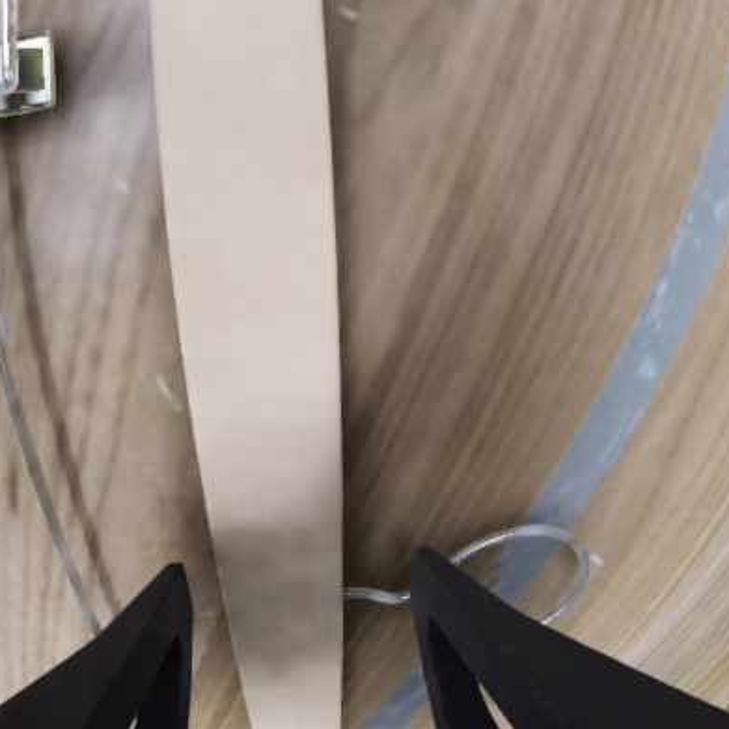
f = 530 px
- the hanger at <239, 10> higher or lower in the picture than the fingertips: higher
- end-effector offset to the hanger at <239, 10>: 1.0cm left, 10.4cm up, 0.6cm forward
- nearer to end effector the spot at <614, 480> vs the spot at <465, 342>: the spot at <465, 342>
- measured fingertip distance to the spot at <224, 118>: 8.7cm
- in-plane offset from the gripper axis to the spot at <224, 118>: 1.2cm left, 8.6cm up
